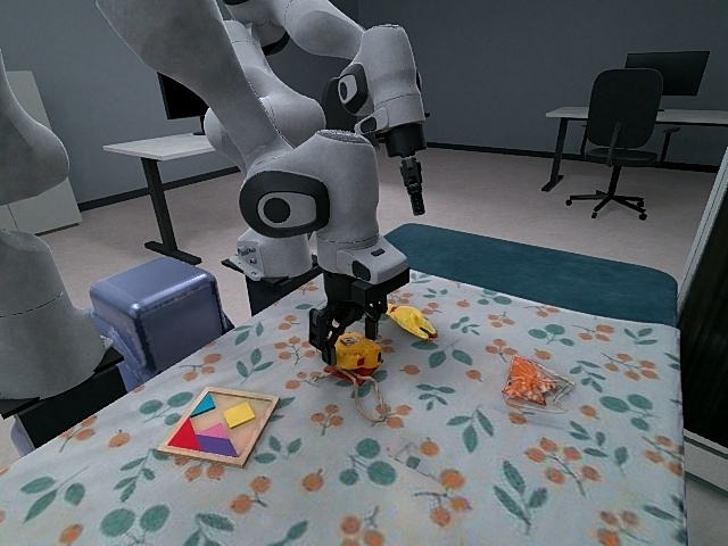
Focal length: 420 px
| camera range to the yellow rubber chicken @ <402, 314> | 0.767 m |
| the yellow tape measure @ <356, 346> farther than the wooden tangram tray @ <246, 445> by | 0.118 m |
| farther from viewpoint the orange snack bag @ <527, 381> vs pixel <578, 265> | pixel <578, 265> |
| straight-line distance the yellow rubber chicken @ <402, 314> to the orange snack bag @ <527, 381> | 0.243 m |
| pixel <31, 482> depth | 0.501 m |
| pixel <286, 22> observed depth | 0.905 m |
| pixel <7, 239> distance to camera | 0.552 m |
